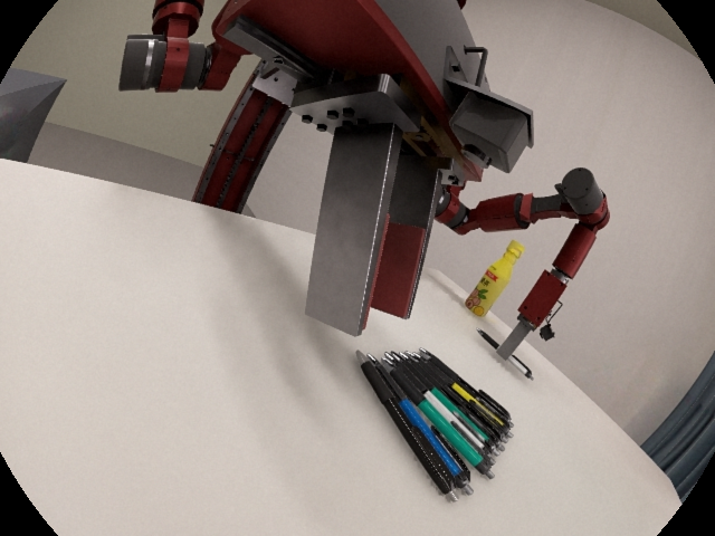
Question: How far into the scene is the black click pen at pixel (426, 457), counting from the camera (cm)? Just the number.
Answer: 14.6

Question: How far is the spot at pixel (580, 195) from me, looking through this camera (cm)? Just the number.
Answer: 29.7

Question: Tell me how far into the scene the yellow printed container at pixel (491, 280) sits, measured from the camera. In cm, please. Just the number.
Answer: 61.9

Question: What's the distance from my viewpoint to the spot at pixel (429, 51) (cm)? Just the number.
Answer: 7.1

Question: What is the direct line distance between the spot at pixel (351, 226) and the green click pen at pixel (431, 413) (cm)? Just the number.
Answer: 17.6

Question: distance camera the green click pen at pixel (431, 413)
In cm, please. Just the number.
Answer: 19.3

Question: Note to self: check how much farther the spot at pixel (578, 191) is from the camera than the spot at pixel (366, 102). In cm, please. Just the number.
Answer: 23.3

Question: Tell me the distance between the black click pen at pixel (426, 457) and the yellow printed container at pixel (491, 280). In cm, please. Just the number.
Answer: 55.7

